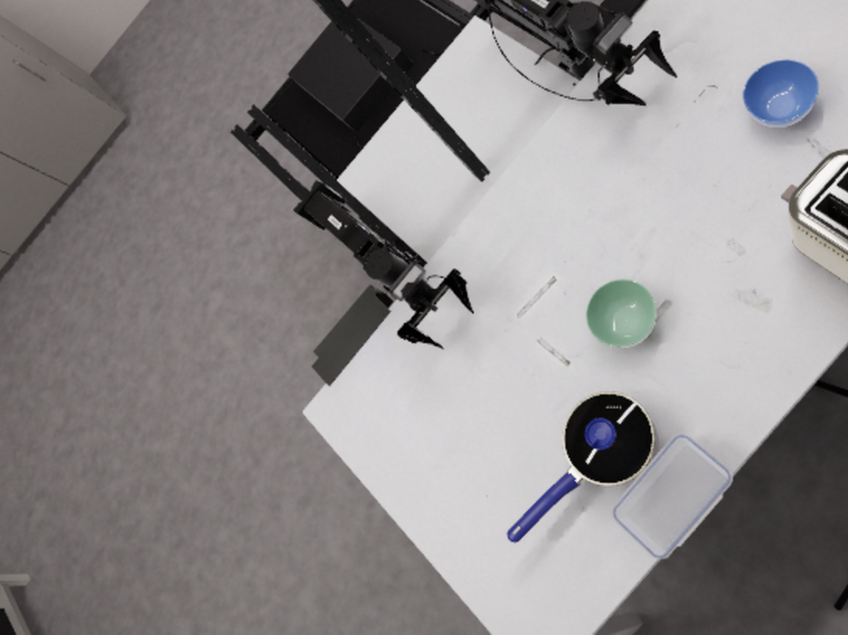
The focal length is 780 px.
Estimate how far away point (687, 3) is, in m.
1.633
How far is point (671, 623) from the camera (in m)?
1.987
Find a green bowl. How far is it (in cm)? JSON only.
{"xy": [628, 308], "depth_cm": 148.3}
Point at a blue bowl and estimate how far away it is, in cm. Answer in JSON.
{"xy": [781, 89], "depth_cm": 148.5}
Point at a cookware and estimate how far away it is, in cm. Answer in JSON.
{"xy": [614, 427], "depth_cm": 130.1}
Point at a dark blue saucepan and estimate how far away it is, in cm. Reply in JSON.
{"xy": [559, 488], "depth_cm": 135.6}
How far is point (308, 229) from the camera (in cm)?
285.3
